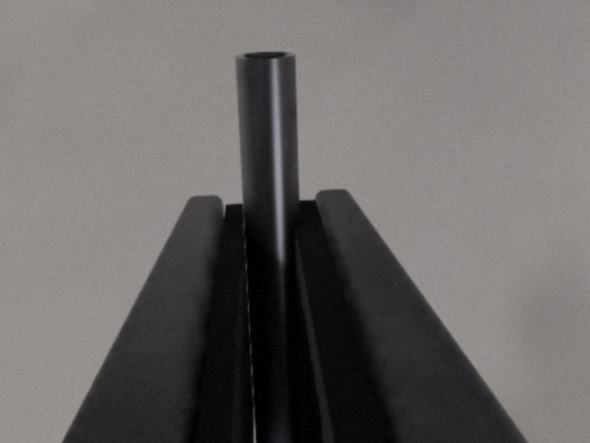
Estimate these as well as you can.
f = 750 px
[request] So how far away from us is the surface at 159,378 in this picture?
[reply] About 4.6 cm.
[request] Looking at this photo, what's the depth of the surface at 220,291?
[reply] I'd say 6.2 cm.
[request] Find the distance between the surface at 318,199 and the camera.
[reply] Close to 8.7 cm.
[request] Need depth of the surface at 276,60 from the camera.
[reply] It's 7.2 cm away.
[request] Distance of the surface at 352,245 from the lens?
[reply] It's about 6.9 cm away.
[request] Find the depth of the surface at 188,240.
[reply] It's about 7.2 cm away.
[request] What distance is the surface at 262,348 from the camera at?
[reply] Depth: 8.2 cm.
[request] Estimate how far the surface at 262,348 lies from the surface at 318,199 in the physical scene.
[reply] 1.8 cm or so.
